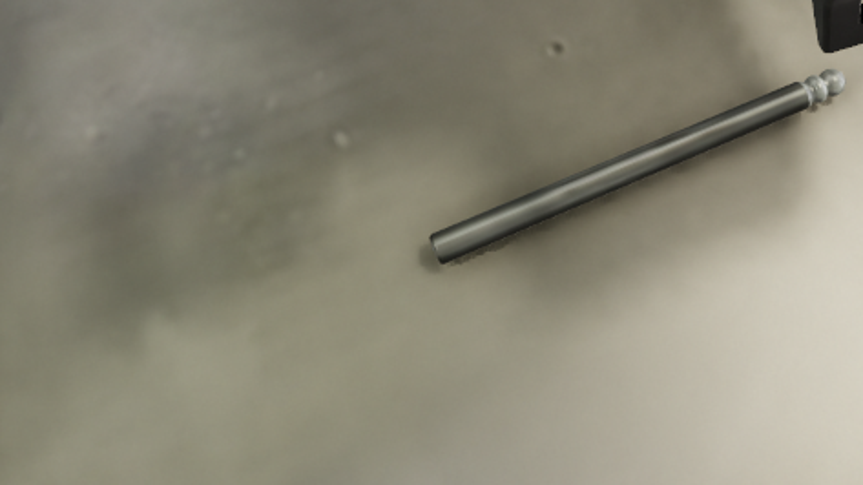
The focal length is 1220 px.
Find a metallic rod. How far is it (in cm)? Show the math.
Location: (464, 241)
Endpoints: (434, 250), (844, 74)
Span in the image = sqrt((844 - 434)^2 + (250 - 74)^2) = 446 px
Actual span: about 14.1 cm
Distance = focal length * actual span / span in the image = 1220 * 14.1 / 446 = 38.6 cm
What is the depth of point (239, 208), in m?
0.376
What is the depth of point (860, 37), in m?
0.326
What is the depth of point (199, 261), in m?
0.368
